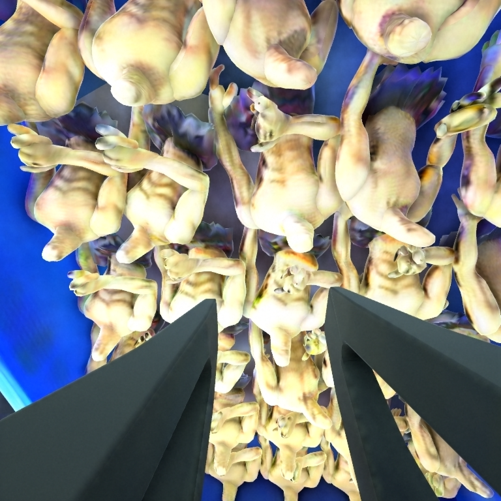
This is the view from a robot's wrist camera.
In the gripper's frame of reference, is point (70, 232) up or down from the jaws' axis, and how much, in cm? The gripper should go 3.2 cm down.
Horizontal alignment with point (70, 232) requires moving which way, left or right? left
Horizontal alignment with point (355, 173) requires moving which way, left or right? right
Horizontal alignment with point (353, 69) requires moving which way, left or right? right
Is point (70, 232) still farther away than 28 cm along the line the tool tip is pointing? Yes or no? No.
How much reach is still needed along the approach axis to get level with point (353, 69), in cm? Looks like 17.5 cm.
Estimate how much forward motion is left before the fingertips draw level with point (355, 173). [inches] Roughly 4.0 in.
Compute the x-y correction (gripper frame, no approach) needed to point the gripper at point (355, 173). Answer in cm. It's 5.2 cm right and 1.7 cm up.
